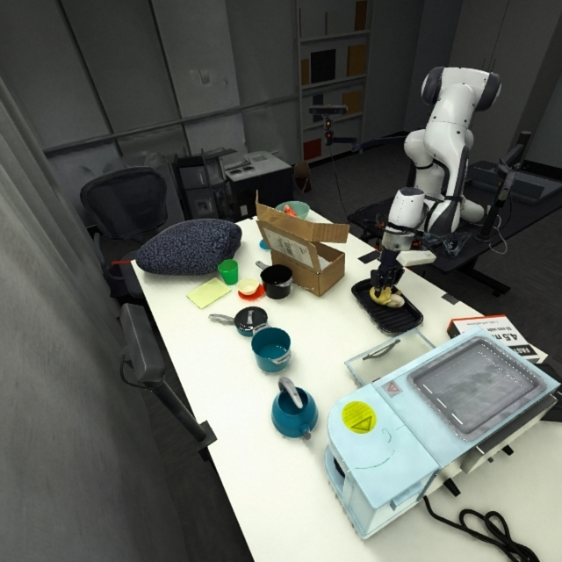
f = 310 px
[request] How much is the distance from the teal kettle at (x=300, y=421) to the teal pot at (x=272, y=360)?
a) 357mm b) 173mm
[reply] b) 173mm
[request] How much is the distance from the dark blue speckled cushion at (x=195, y=240) to the light blue toaster oven at (x=464, y=405)?
a) 1873mm b) 980mm
[reply] b) 980mm
[request] How much is the distance from the black pot at (x=280, y=273) to the brown box at (x=302, y=249)?
a) 776mm b) 210mm c) 1494mm d) 404mm
[reply] b) 210mm
